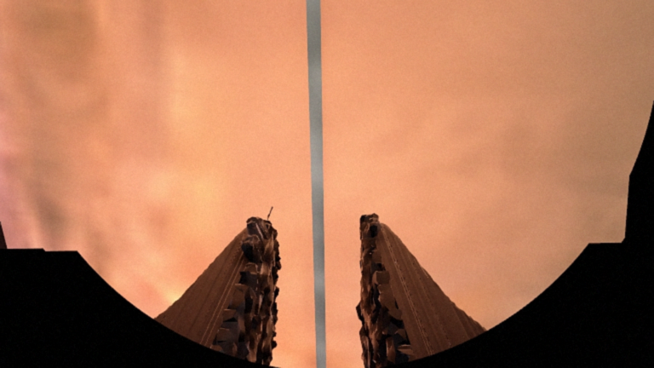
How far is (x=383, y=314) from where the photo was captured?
0.080m

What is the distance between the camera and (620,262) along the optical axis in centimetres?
1.6

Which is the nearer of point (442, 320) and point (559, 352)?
point (559, 352)

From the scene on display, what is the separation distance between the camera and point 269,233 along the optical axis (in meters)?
0.101

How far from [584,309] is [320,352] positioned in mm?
144

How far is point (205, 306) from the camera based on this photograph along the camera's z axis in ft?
0.246

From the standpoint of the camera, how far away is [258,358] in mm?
96

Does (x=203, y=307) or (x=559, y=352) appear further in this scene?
(x=203, y=307)

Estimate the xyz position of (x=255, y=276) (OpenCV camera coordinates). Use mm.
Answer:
(-10, 13, 86)

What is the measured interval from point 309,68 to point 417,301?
0.177 feet

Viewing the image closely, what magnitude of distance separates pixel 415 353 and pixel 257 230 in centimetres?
3.9

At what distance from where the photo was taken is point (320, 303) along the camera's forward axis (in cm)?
14.6

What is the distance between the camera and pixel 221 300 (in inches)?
3.02

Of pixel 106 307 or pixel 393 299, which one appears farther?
pixel 393 299

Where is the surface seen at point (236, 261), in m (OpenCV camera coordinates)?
(-0.013, 0.011, 0.089)

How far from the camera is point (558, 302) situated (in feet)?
0.055
